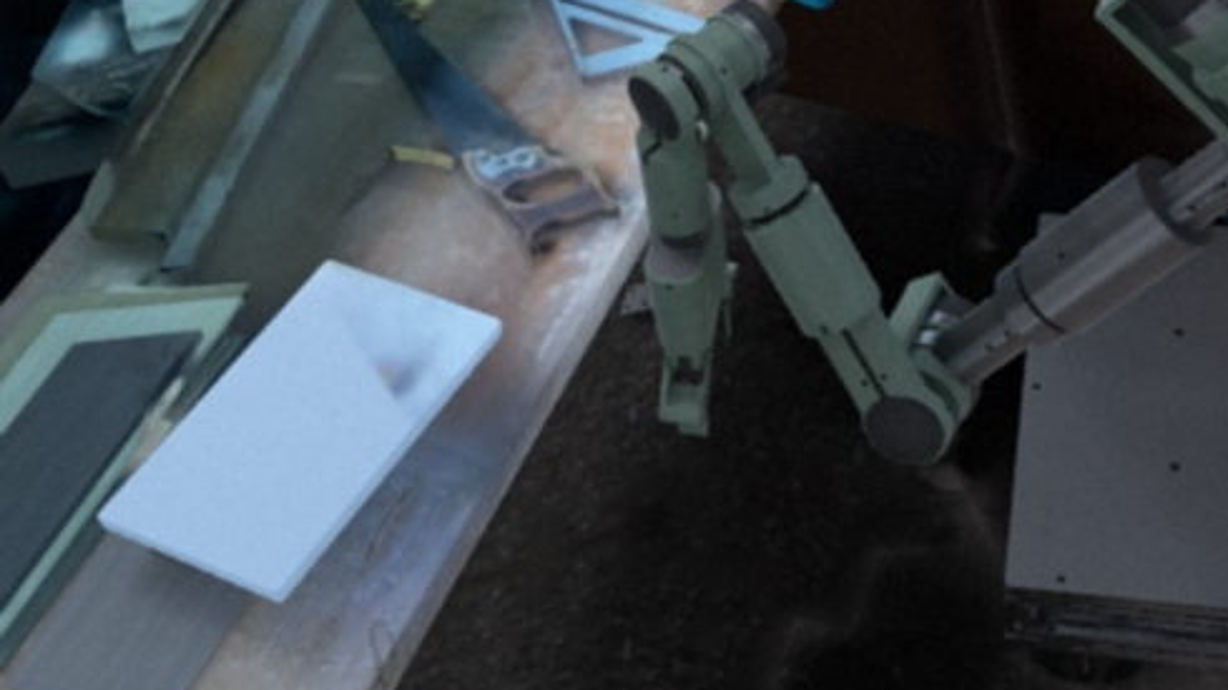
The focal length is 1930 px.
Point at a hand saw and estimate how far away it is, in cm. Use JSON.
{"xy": [490, 169], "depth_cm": 197.4}
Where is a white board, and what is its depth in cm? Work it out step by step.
Position in the image: (290, 477)
Opposite edges: (185, 564), (412, 288)
Span in the image = √((412 - 185)² + (564 - 288)²) = 357 px
True span ≈ 30.7 cm
Depth = focal length × true span / span in the image = 1930 × 30.7 / 357 = 166.0 cm
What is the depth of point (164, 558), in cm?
170.7
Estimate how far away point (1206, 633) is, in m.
2.149
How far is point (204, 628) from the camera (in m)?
1.657
